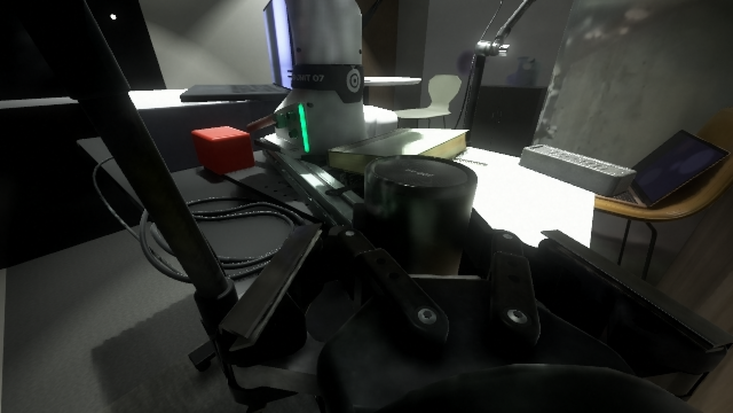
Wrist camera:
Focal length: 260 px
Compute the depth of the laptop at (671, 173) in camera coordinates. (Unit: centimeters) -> 80.5 centimetres
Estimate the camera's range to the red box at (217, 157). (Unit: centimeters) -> 46.5 centimetres
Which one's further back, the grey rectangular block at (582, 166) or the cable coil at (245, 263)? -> the grey rectangular block
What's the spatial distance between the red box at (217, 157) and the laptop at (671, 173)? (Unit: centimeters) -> 124.5 centimetres
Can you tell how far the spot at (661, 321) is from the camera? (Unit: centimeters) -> 7.8 centimetres
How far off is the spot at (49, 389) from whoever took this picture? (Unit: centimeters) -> 103.0 centimetres
